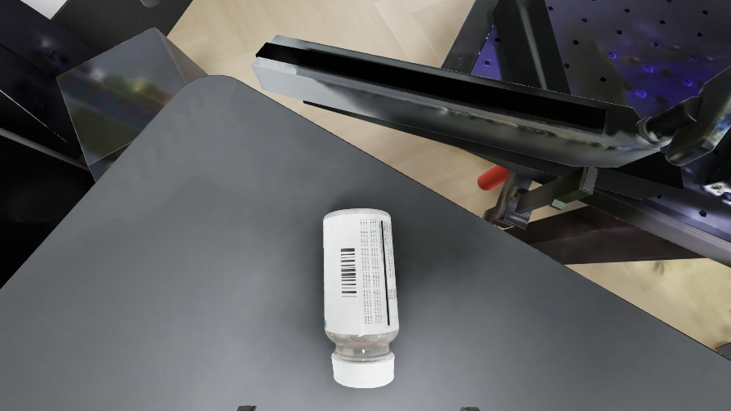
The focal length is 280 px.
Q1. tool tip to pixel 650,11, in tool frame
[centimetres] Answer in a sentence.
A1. Your fingertips get to pixel 650,11 if you move the hand 30.0 centimeters right, 24.8 centimeters up and 19.3 centimeters forward.

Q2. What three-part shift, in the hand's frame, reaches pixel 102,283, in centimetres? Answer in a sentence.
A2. Reaching pixel 102,283 means the fingers travel 19.8 centimeters left, 0.4 centimeters up and 10.9 centimeters forward.

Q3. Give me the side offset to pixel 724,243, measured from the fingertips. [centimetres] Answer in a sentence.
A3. Taken left-right from the claw, pixel 724,243 is located 30.4 centimeters right.

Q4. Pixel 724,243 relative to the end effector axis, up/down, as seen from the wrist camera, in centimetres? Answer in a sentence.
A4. To line the gripper up with pixel 724,243 in its own frame, it must move 3.6 centimeters up.

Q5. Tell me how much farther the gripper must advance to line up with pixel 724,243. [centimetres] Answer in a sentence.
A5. Only counting the approach direction, pixel 724,243 is forward of the fingertip plane by 11.3 centimeters.

